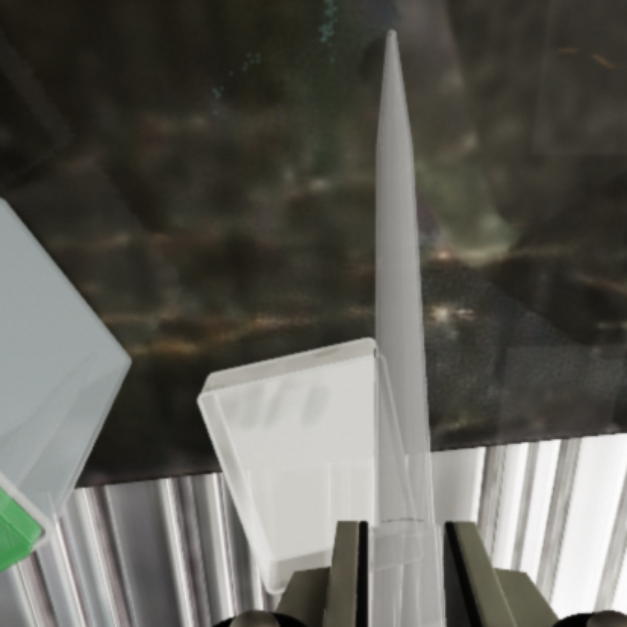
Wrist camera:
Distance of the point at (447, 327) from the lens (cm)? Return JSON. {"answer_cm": 29.3}
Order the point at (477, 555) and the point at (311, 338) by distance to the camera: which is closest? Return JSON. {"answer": "point at (477, 555)"}
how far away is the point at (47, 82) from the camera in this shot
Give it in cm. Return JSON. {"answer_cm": 26.2}
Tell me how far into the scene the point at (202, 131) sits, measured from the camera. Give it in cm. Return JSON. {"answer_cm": 26.8}
